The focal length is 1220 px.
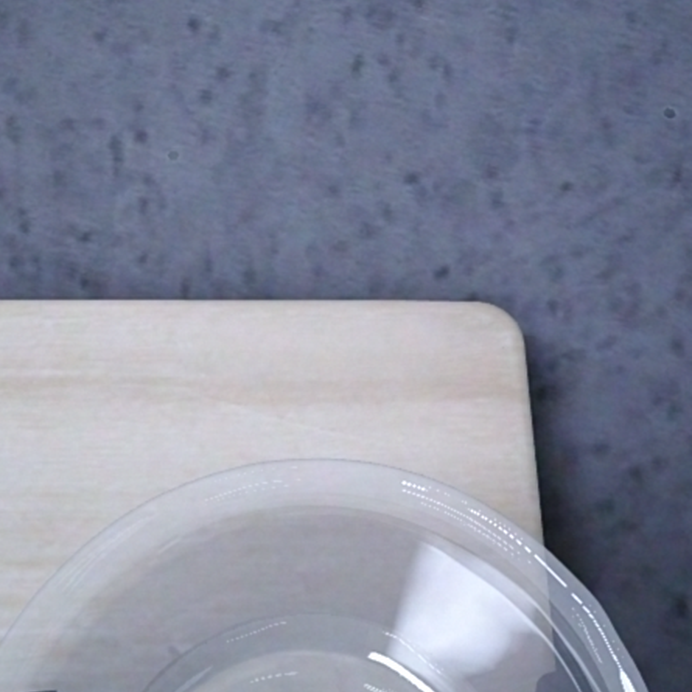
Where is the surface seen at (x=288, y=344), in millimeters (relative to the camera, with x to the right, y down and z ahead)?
(-9, 0, 182)

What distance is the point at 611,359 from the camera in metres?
0.21

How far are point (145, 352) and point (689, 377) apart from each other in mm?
91

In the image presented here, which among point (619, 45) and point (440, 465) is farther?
point (619, 45)

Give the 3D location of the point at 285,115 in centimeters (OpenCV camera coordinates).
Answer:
(-1.1, -4.3, 22.4)

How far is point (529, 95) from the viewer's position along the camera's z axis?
229 mm

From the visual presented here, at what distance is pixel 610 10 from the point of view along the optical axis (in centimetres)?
23.9

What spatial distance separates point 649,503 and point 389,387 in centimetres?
4.8

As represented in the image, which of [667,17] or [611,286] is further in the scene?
[667,17]

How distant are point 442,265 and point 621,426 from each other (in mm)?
41

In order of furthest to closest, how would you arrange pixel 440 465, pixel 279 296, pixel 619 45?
pixel 619 45, pixel 279 296, pixel 440 465

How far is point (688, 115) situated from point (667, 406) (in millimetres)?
60

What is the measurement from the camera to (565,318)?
209 millimetres

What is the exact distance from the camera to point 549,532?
0.632ft

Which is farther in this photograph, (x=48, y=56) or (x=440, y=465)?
(x=48, y=56)

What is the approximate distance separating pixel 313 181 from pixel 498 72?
0.143ft

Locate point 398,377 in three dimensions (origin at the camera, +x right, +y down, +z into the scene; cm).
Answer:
(0.8, 0.5, 18.1)

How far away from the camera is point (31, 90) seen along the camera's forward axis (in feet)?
0.74

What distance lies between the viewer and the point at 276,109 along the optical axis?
8.85 inches

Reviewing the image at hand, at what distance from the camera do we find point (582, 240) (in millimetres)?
215

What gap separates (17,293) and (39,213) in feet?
0.05

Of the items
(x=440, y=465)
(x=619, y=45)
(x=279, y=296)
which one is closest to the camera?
(x=440, y=465)

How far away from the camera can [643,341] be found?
207 millimetres
